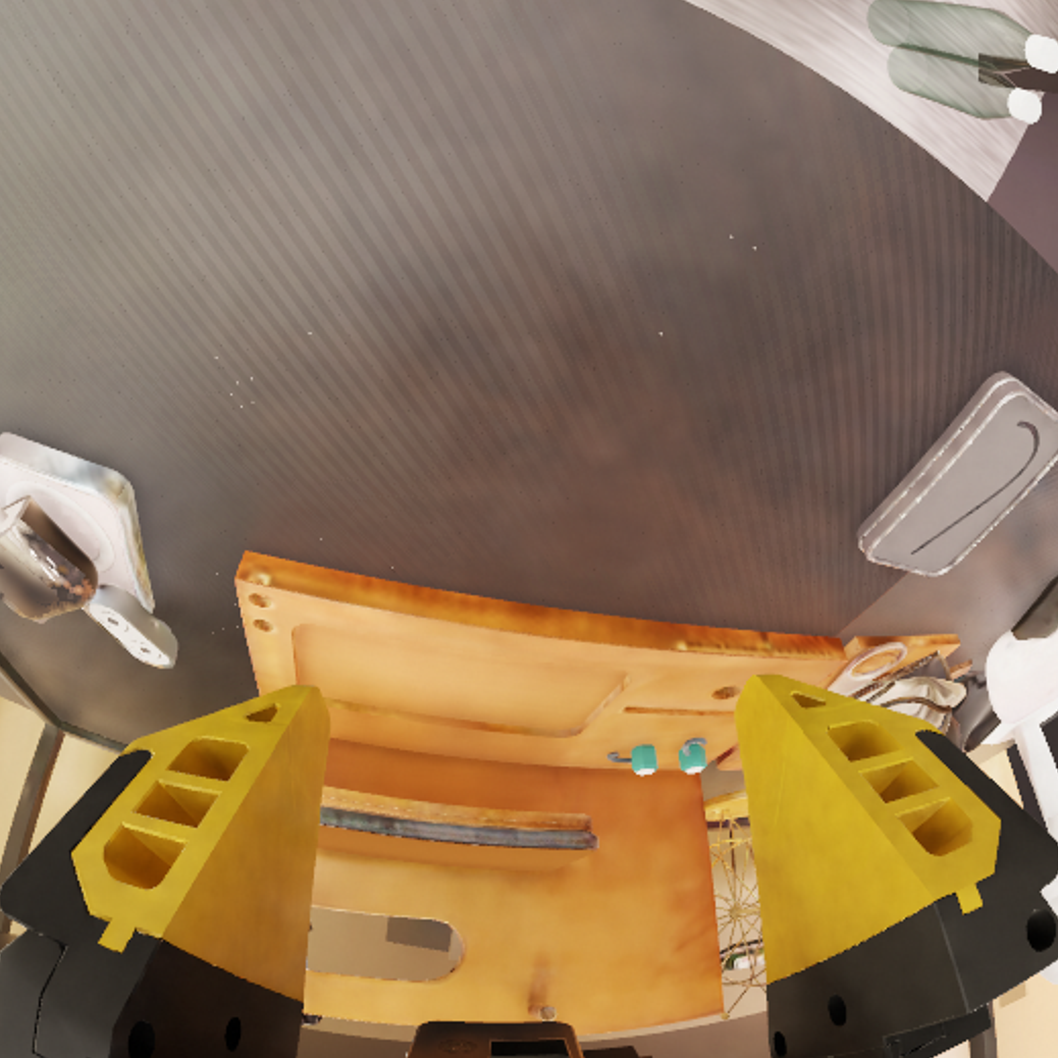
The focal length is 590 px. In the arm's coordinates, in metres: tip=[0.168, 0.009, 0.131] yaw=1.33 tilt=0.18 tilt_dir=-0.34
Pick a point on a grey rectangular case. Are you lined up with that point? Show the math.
Grey rectangular case: at (987, 441)
Spot straight below the gripper: (533, 432)
Offset right in the picture ≈ 0.156 m
Offset up in the picture ≈ 0.010 m
Picture right, in the arm's axes = (cos(yaw), sin(yaw)) = (cos(1.33), sin(1.33)) = (0.238, 0.971)
Picture up, in the arm's axes = (-sin(yaw), cos(yaw)) = (-0.971, 0.238)
Move = offset right × picture right + offset up × picture up = 0.156 × (0.238, 0.971) + 0.010 × (-0.971, 0.238) = (0.027, 0.154) m
New position = tip + move = (0.168, 0.009) + (0.027, 0.154) = (0.195, 0.163) m
Distance to move = √(0.027² + 0.154²) = 0.156 m
Lined up (within 0.02 m)? 0.156 ≥ 0.02, so no
